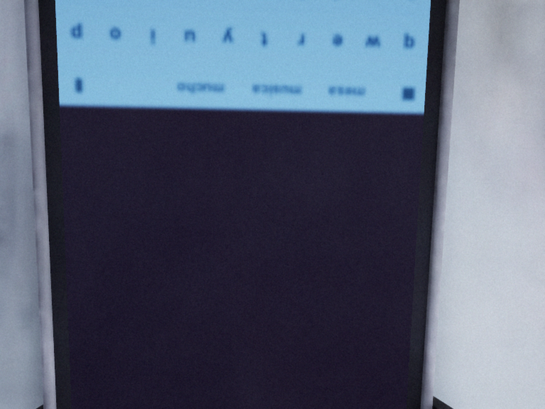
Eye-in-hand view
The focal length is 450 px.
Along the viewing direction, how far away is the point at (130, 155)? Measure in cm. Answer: Approximately 8.9 cm
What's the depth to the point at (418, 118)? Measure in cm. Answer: Approximately 9.0 cm
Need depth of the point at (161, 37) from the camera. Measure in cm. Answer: Approximately 8.6 cm
